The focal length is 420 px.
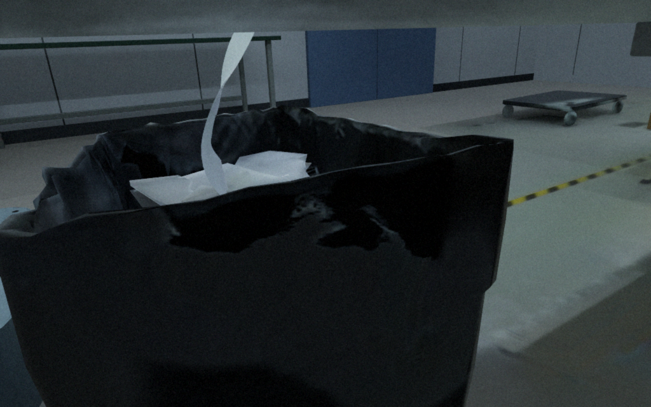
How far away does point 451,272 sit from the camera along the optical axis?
43.5 centimetres

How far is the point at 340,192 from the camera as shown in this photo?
335 mm

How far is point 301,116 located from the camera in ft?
2.051

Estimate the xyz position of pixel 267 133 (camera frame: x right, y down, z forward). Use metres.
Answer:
(-0.090, -0.110, 0.659)

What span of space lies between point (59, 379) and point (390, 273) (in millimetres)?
267

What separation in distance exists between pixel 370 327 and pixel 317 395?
8.5 centimetres

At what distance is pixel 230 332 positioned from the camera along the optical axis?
1.073 ft

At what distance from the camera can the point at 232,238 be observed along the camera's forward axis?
30.1 centimetres

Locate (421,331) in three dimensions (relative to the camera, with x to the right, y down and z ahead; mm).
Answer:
(103, 137, 451)

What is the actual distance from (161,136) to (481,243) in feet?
1.394

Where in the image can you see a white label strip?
(233, 55)

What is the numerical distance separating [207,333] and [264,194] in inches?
4.46

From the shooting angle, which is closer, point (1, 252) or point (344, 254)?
point (1, 252)

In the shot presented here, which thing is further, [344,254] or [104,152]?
[104,152]

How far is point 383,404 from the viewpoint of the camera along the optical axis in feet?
1.523

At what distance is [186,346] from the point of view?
0.313 meters

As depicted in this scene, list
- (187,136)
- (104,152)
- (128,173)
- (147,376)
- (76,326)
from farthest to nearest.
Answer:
(187,136) → (128,173) → (104,152) → (147,376) → (76,326)

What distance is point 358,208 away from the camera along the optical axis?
13.89 inches
